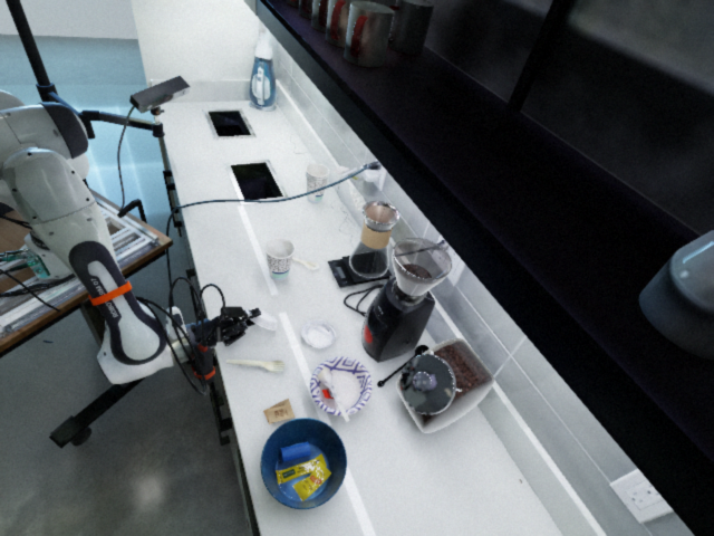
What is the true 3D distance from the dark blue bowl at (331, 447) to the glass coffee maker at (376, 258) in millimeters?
562 mm.
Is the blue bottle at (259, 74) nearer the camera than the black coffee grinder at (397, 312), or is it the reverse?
The black coffee grinder.
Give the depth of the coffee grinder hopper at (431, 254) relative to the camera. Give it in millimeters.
893 mm.
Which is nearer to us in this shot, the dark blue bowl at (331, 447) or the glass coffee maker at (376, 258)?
The dark blue bowl.
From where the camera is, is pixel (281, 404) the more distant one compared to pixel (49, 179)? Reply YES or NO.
YES.
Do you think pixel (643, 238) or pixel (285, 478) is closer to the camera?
Pixel (643, 238).
